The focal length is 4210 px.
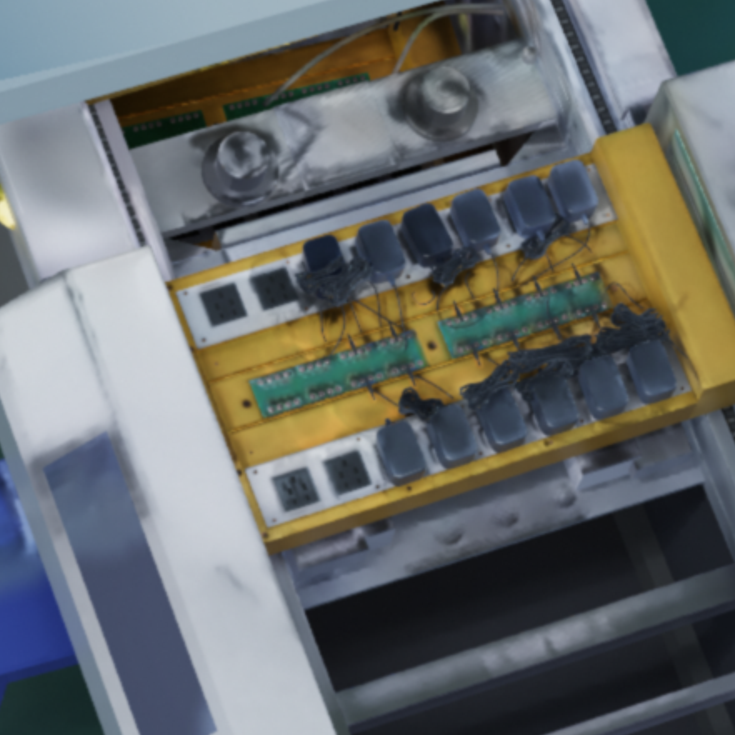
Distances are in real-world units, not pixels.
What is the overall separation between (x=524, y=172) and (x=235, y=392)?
40.4 centimetres

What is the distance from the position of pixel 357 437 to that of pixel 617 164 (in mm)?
415

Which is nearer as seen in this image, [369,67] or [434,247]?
[434,247]

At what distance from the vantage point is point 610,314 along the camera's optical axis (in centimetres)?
446.6

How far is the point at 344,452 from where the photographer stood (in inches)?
171.62

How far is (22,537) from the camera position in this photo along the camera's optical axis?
4.645m

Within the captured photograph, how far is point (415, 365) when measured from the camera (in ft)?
14.469

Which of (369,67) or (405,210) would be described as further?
(369,67)

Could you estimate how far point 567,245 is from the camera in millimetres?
4489

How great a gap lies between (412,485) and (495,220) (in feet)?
0.995

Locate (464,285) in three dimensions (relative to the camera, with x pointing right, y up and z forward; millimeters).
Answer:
(102, 86, 4457)

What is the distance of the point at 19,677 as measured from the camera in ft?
15.164

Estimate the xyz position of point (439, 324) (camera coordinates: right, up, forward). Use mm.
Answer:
(75, 46, 4431)

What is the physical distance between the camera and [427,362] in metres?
4.413

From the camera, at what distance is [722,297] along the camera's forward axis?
4.437 m

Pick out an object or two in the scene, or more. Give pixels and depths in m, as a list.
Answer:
- filled yellow test board (419, 299): 4.445 m

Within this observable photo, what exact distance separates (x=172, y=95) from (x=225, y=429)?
73.7 centimetres
